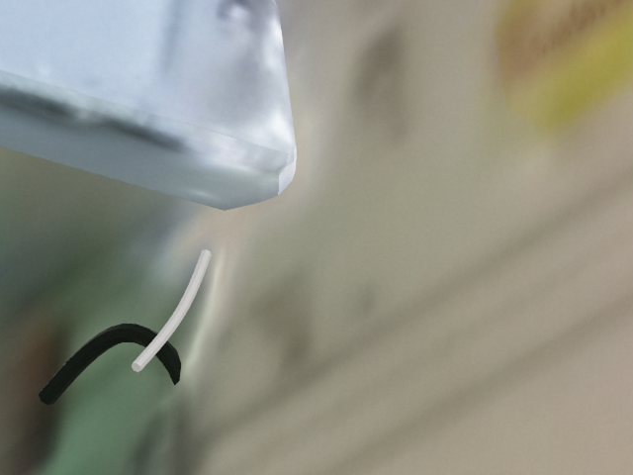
Judging by eye, point 285,185 is 54.6 cm from the camera.
The direct distance between point 5,23 and point 286,138 works out to 5.7 cm.
Going straight from point 126,95 to point 291,149 covers 3.3 cm.
The depth of point 119,9 is 52.8 cm.
The z-distance from the camera to point 168,15 is 53.2 cm.
Point 291,149 lies at roughly 53.2 cm from the camera.
From the viewpoint of this photo, point 5,23 is 51.7 cm away.
